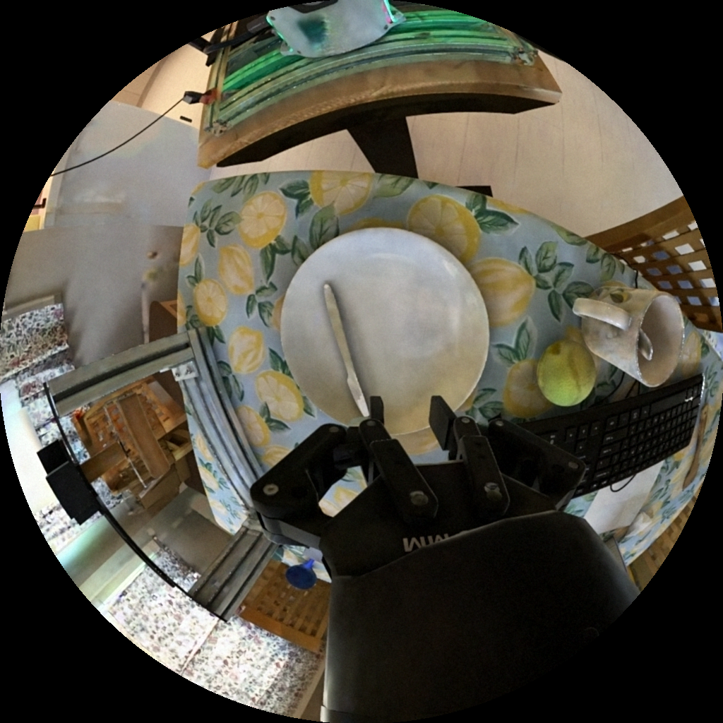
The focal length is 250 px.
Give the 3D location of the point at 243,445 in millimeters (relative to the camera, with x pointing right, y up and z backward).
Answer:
(-199, -142, -373)

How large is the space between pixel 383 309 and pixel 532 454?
0.641ft

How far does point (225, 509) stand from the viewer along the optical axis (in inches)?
20.79

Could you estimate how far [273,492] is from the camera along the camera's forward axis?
0.071m

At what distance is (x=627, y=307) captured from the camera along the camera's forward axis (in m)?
0.121

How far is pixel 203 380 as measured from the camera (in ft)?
1.054

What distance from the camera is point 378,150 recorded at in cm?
37.9

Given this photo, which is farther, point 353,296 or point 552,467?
point 353,296

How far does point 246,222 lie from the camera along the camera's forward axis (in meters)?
0.270

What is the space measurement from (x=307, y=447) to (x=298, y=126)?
1.427ft

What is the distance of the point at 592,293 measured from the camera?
0.181 meters

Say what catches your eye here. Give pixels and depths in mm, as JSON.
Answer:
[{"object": "chair", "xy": [298, 637], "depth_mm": 648}, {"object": "knife", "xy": [351, 378], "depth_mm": 267}, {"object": "white mug", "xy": [617, 324], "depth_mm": 123}, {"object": "green ball", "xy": [575, 367], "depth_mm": 164}]

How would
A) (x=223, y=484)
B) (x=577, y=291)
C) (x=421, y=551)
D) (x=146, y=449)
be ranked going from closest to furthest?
1. (x=421, y=551)
2. (x=577, y=291)
3. (x=146, y=449)
4. (x=223, y=484)

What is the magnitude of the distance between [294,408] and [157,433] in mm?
951

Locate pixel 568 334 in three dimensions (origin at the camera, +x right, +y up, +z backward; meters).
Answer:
(0.228, 0.030, -0.208)

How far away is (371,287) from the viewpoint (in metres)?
0.247

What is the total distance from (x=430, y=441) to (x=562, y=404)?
16.4cm

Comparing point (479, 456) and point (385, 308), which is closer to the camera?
point (479, 456)
